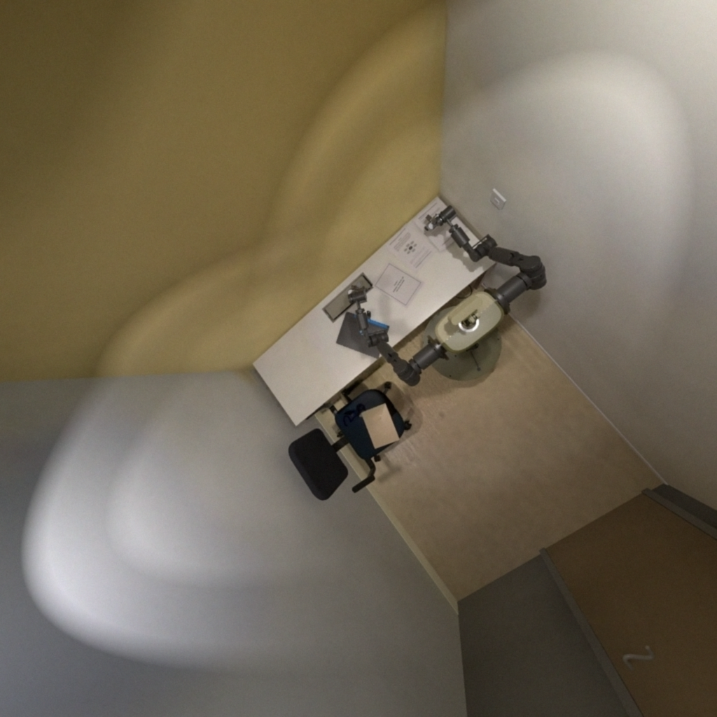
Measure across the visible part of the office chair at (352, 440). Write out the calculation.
Real size ≈ 65.9 cm
Edges: (328, 403), (374, 473)
Apparent size = √((374 − 328)² + (473 − 403)²) = 84 px
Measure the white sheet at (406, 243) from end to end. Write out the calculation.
Real size ≈ 29.2 cm
Edges: (395, 234), (426, 261)
Apparent size = √((426 − 395)² + (261 − 234)²) = 41 px
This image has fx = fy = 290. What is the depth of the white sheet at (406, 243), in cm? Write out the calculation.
Distance from the camera = focal length × real size / apparent size = 290 × 29.2 / 41 = 206.5 cm
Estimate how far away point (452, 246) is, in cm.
196.2
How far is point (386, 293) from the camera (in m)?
2.069
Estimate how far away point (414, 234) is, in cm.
202.4
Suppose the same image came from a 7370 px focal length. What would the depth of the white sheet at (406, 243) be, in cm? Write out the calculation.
Distance from the camera = focal length × real size / apparent size = 7370 × 29.2 / 41 = 5248.9 cm
